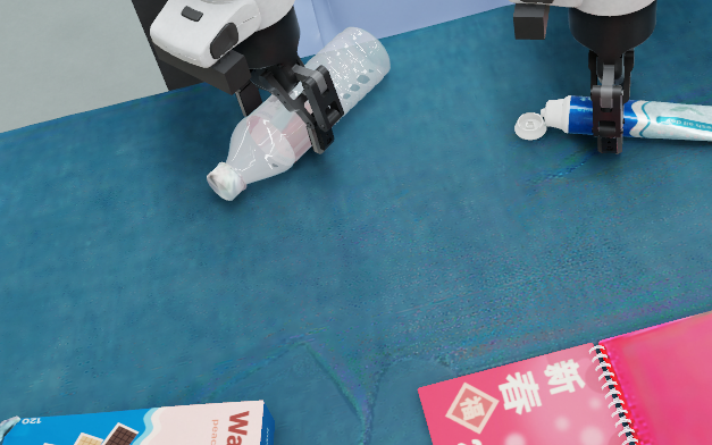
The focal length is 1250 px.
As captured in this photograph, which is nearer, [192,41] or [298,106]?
[192,41]

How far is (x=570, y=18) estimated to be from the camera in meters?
1.065

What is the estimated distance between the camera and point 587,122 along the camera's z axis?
1.157 metres

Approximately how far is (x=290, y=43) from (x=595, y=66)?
0.268 meters

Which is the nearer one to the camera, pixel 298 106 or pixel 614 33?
pixel 614 33

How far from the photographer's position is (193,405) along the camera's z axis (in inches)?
40.34

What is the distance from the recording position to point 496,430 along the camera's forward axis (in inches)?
39.12

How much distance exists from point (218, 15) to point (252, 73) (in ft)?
0.416

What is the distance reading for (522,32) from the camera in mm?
1049

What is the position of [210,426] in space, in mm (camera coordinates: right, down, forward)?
(-117, 164, 1008)

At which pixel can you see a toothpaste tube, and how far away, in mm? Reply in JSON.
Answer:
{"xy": [704, 120], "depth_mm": 1143}

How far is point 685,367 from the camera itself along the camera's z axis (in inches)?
39.03

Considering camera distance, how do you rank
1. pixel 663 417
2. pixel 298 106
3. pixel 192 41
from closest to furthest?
pixel 663 417 < pixel 192 41 < pixel 298 106

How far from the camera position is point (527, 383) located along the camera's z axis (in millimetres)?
1015

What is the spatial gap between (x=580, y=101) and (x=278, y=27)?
29.0cm

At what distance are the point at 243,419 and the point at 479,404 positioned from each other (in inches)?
7.52

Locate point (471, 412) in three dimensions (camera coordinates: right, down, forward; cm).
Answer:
(9.4, 15.4, 100.9)

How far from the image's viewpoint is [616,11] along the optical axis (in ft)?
3.325
